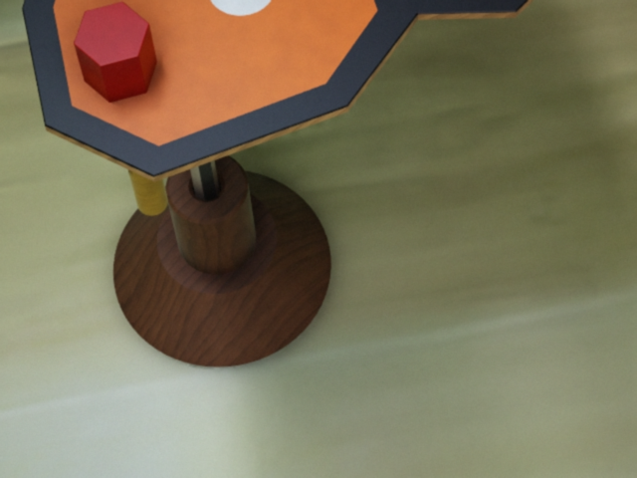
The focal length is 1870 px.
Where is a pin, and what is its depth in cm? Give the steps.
Position in the image: (102, 43)
Edge pixels: (104, 6), (128, 97)
Size in the image = sqrt((128 - 104)^2 + (97 - 6)^2) = 94 px
Actual size ≈ 2.1 cm
Depth = focal length * actual size / size in the image = 1870 * 2.1 / 94 = 41.8 cm
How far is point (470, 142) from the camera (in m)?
0.660
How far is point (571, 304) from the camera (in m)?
0.632
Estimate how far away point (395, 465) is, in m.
0.609
